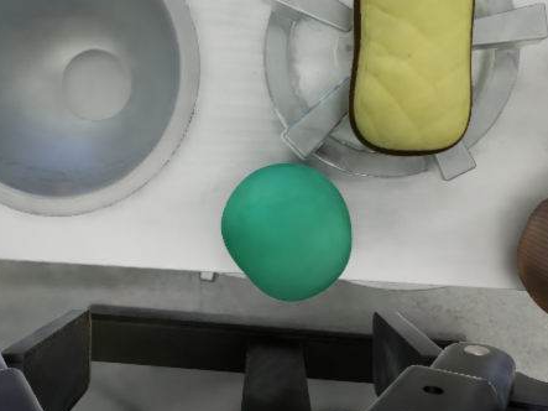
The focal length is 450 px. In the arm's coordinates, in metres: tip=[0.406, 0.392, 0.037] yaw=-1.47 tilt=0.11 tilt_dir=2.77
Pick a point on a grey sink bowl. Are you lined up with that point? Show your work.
Grey sink bowl: pixel (98, 36)
Where the gripper would land: (248, 272)
Error right in the image ≈ -0.108 m
Error up in the image ≈ 0.133 m
Image right, in the arm's axes = (cos(yaw), sin(yaw)) = (cos(-1.47), sin(-1.47)) = (0.101, -0.995)
Image up, in the arm's axes = (-sin(yaw), cos(yaw)) = (0.995, 0.101)
Move = error right × image right + error up × image up = -0.108 × (0.101, -0.995) + 0.133 × (0.995, 0.101) = (0.121, 0.121) m
Target = tip + move = (0.406, 0.392) + (0.121, 0.121) = (0.527, 0.513) m
Distance to move = √(0.121² + 0.121²) = 0.171 m
Lined up (within 0.02 m)? 0.171 ≥ 0.02, so no
